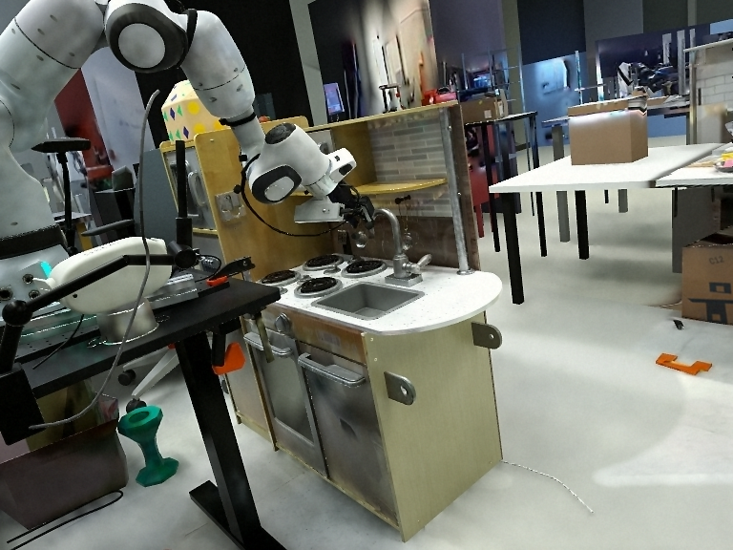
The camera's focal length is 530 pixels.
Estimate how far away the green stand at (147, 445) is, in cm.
169.1
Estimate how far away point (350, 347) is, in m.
1.213
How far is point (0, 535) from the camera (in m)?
1.598
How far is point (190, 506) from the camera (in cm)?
156.8
